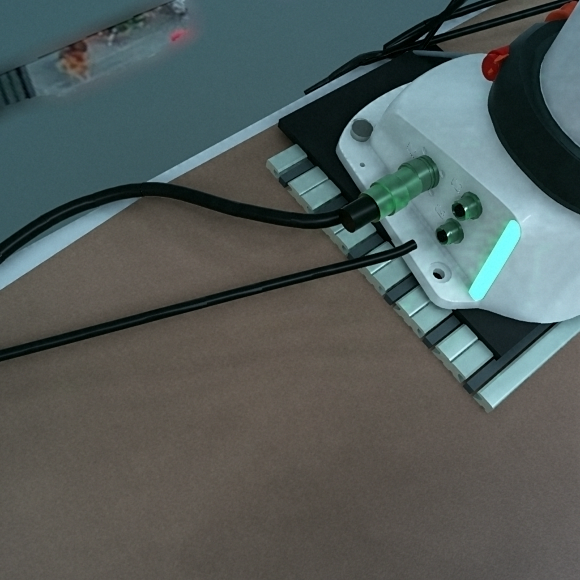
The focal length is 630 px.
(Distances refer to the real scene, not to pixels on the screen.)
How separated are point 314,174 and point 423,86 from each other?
10.0cm

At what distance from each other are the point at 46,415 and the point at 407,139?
0.956ft

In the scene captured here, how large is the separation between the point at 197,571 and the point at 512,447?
21.1 cm

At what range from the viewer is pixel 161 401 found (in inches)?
15.45

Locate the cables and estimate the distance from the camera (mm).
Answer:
(133, 323), 381 mm

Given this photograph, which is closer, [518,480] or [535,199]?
[535,199]

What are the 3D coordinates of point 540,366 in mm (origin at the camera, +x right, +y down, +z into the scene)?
(169, 52, 429)

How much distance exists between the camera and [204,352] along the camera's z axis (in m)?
0.411

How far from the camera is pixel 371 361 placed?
0.424 metres

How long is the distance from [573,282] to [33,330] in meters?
0.345

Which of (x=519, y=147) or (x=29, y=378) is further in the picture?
(x=29, y=378)

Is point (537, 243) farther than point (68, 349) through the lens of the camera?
No

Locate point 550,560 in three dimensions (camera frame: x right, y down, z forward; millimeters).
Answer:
(157, 163, 381)

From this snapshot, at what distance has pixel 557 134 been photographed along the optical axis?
0.329 m

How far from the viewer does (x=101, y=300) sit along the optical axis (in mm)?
416

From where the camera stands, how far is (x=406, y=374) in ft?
1.390

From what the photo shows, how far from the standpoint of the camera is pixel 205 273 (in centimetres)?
43.7

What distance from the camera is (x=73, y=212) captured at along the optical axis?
17.29 inches
